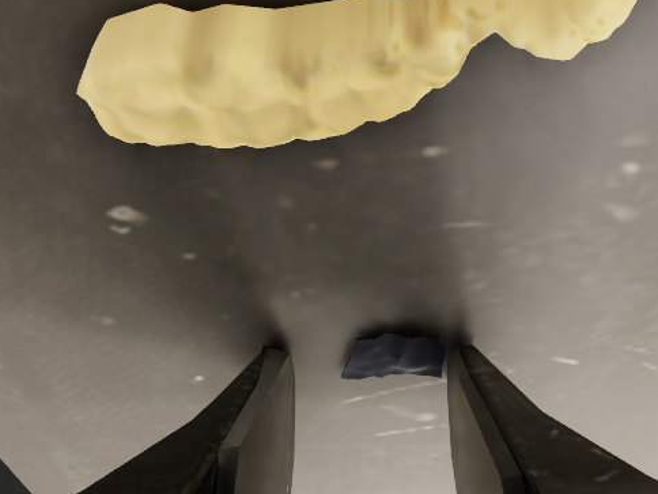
Q: Compute the depth of the yellow dental arch model @ (140, 86) in camera coordinates.
A: 3.5in
Q: Which is farther out, the black articulating paper strip @ (384, 358) or the spot at pixel (514, 116)?
A: The black articulating paper strip @ (384, 358)
Q: Please report the distance between the lens and the spot at pixel (37, 157).
A: 4.5in
Q: Which sits in front relative to the camera, the spot at pixel (620, 136) or the spot at pixel (233, 374)?
A: The spot at pixel (620, 136)
